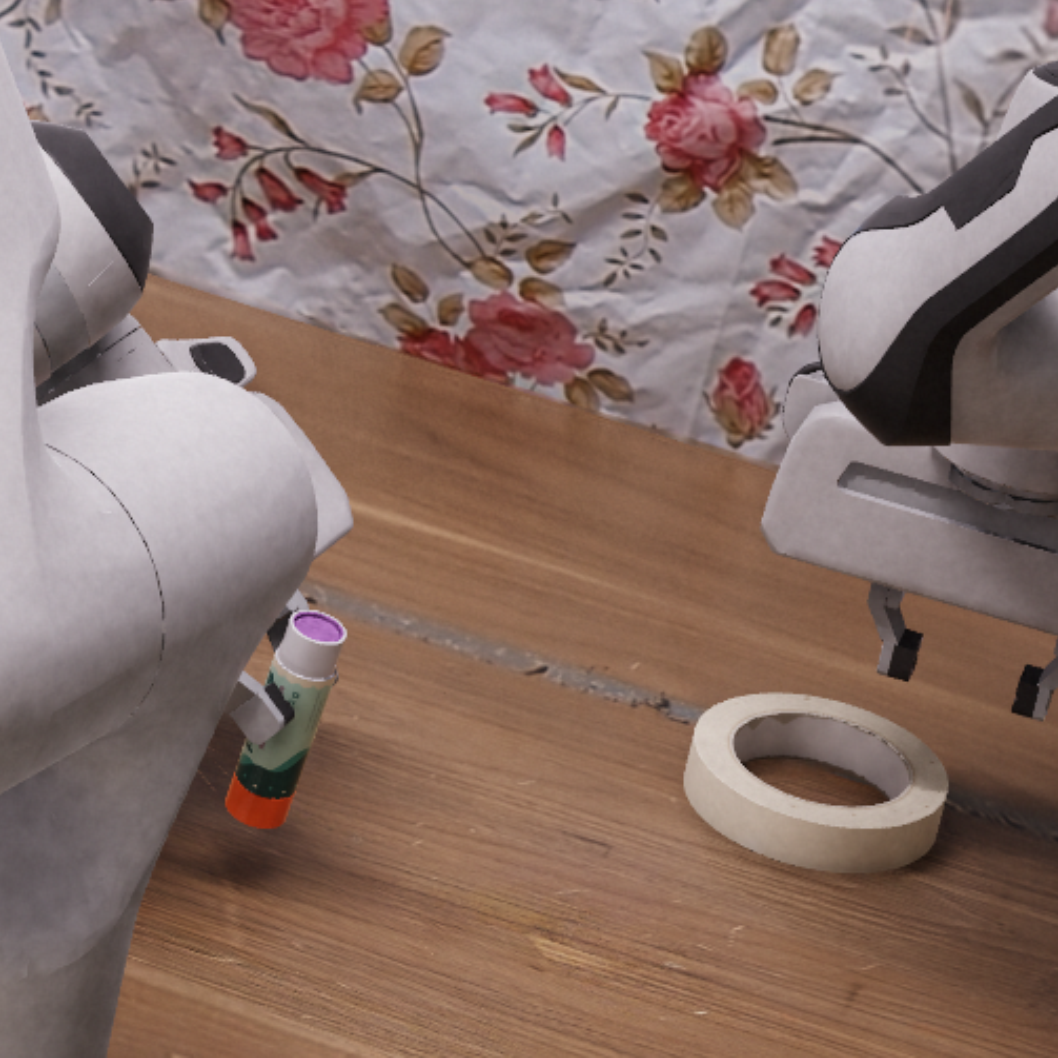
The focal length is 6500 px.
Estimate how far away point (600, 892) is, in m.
2.769
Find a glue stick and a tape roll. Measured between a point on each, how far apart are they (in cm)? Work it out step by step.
Glue stick: at (270, 766), depth ≈ 269.3 cm
Tape roll: at (718, 739), depth ≈ 285.8 cm
Gap across the image ≈ 19.7 cm
Depth gap = 285.8 − 269.3 = 16.5 cm
Straight-line distance = √(gap across the image² + depth gap²) = √(19.7² + 16.5²) = 25.7 cm
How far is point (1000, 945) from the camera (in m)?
2.789
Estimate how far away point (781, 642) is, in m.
3.000
